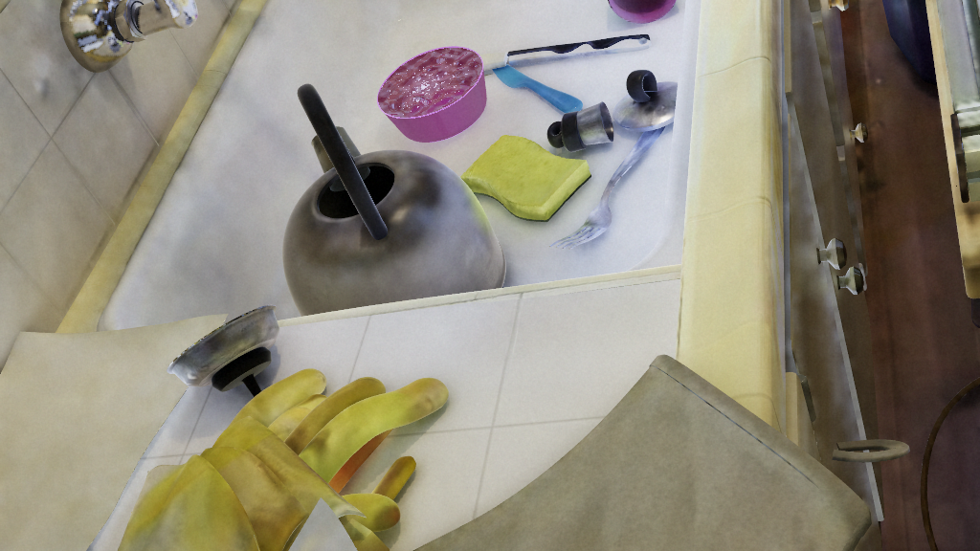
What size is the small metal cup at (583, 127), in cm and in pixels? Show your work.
Actual size ≈ 6.6 cm
Edge pixels: (547, 137), (611, 120)
Size in the image = √((611 − 547)² + (137 − 120)²) = 66 px
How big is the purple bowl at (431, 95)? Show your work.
Actual size ≈ 11.2 cm
Edge pixels: (385, 115), (484, 76)
Size in the image = √((484 − 385)² + (115 − 76)²) = 106 px
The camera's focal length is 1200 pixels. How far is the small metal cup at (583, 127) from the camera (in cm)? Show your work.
Distance = focal length × actual size ÷ size in the image = 1200 × 6.6 ÷ 66 = 120.0 cm
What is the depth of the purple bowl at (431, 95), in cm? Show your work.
Distance = focal length × actual size ÷ size in the image = 1200 × 11.2 ÷ 106 = 126.8 cm
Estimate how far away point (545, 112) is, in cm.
125.5
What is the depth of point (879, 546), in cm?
145.7
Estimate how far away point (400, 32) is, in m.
1.481
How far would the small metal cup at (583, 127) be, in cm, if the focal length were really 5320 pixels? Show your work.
Distance = focal length × actual size ÷ size in the image = 5320 × 6.6 ÷ 66 = 532.0 cm
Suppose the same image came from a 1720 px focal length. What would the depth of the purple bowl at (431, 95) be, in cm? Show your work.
Distance = focal length × actual size ÷ size in the image = 1720 × 11.2 ÷ 106 = 181.7 cm
